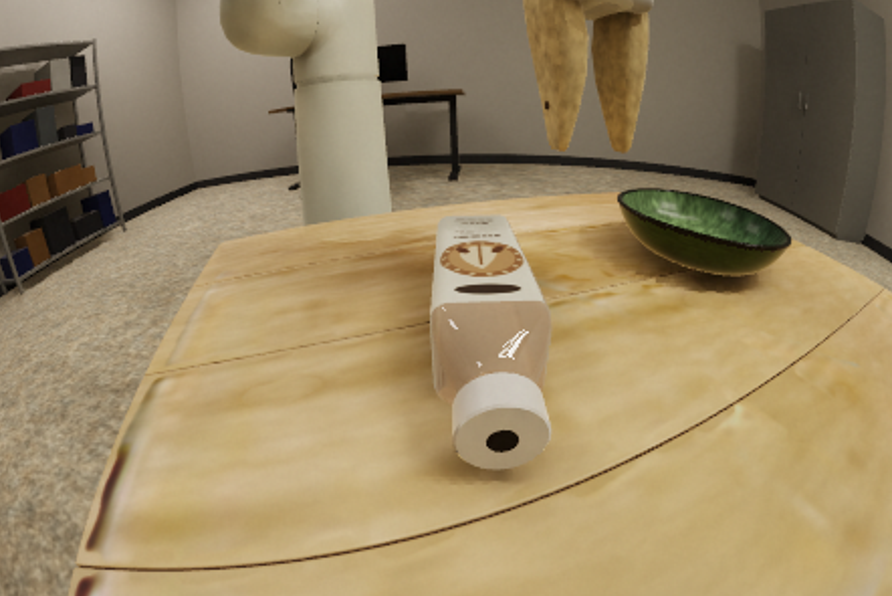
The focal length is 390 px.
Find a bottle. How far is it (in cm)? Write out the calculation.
Location: (495, 298)
Edge pixels: (430, 311), (548, 306)
Size in pixels = sqrt((548 - 430)^2 + (311 - 306)^2) = 118 px
True size: about 5.4 cm
Depth = focal length * true size / size in pixels = 390 * 5.4 / 118 = 17.8 cm
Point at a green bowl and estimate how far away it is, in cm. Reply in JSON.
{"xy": [735, 251], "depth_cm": 26.3}
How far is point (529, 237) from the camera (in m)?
0.416
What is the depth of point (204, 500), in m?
0.143
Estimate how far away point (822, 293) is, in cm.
27.5
